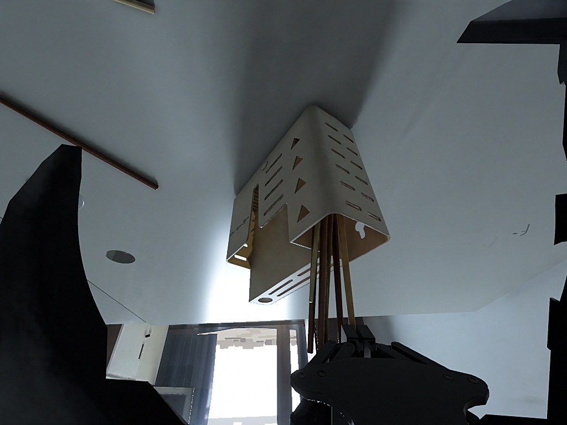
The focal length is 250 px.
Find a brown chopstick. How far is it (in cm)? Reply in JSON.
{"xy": [31, 117], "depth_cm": 29.5}
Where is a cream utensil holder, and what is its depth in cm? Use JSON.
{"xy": [296, 202], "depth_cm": 24.0}
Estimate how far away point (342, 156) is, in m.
0.263
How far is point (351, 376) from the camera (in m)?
0.122
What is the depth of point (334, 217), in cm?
26.5
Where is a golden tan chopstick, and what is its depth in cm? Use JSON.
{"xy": [345, 260], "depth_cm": 21.8}
